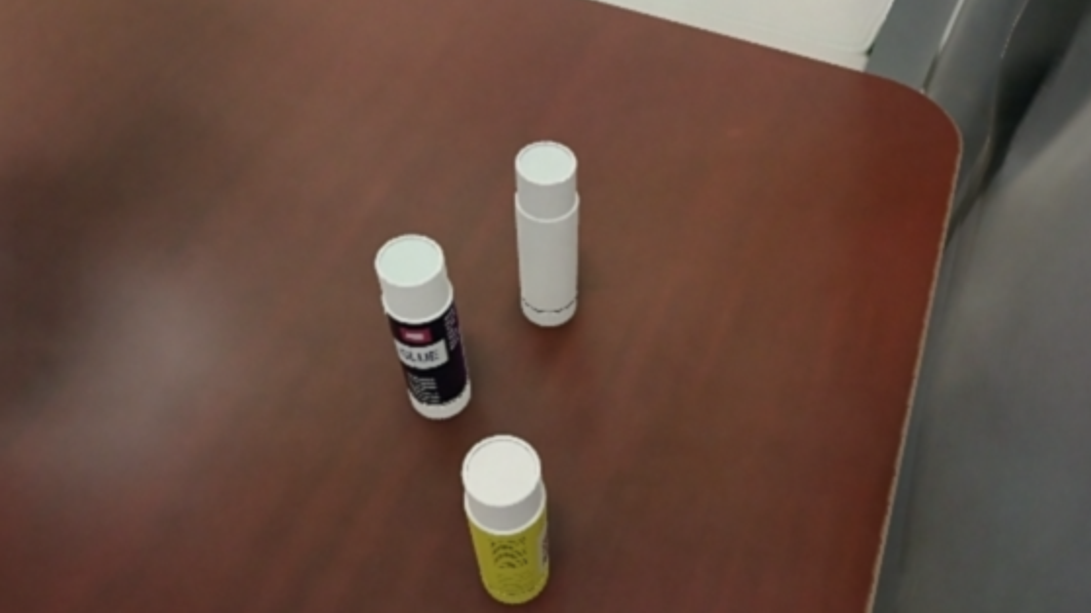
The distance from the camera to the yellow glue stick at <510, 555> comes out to 26.5 centimetres.
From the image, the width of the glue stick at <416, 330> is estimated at 2.4 centimetres.
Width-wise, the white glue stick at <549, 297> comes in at 2.3 centimetres.
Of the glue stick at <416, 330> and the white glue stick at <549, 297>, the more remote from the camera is the white glue stick.
